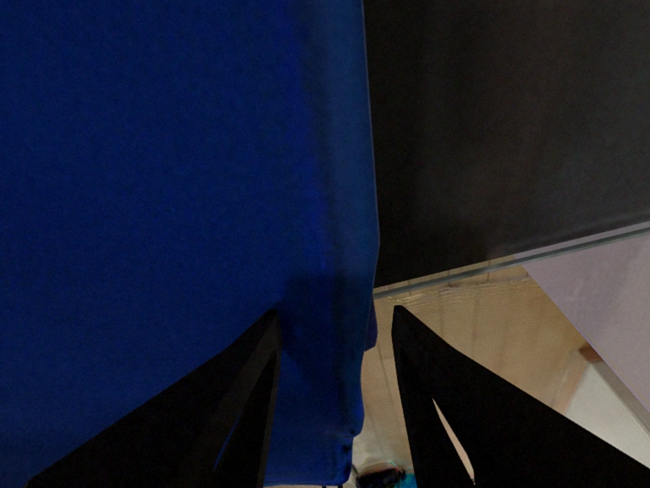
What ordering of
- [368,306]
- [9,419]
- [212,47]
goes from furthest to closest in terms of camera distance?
[9,419]
[368,306]
[212,47]

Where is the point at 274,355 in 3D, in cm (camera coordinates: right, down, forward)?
(-1.6, 3.6, 10.2)

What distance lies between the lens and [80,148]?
0.232ft

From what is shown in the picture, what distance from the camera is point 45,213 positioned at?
0.083 m

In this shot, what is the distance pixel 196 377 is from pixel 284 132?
0.174 ft

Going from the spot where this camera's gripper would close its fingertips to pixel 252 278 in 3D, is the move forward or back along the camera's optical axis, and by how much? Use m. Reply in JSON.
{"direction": "back", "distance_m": 0.017}

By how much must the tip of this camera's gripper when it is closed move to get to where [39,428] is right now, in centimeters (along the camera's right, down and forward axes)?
(-13.8, 5.9, 3.4)

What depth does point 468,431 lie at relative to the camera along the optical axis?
0.182 ft

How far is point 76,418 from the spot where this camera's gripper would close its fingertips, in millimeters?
136

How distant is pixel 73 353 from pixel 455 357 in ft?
0.451

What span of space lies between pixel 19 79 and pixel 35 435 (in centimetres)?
17.3

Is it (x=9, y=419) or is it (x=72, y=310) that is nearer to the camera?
(x=72, y=310)

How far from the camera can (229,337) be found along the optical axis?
118 millimetres

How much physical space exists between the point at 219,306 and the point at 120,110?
65 millimetres

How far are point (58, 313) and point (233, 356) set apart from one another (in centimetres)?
7.8

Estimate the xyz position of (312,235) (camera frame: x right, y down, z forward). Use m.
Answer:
(-0.003, -0.002, 0.083)

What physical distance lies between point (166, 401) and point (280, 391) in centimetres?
8.9

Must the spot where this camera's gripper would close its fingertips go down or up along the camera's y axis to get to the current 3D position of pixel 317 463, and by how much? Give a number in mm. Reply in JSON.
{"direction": "down", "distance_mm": 96}

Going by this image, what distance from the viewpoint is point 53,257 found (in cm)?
9.3

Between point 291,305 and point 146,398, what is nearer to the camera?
point 291,305

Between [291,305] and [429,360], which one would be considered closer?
[429,360]

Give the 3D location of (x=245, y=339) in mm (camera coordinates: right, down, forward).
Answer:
(-21, 25, 83)

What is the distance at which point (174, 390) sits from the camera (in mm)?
61

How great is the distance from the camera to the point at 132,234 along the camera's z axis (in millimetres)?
88

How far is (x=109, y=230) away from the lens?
0.087m

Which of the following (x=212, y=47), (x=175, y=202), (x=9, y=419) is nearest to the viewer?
(x=212, y=47)

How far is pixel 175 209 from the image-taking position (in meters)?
0.081
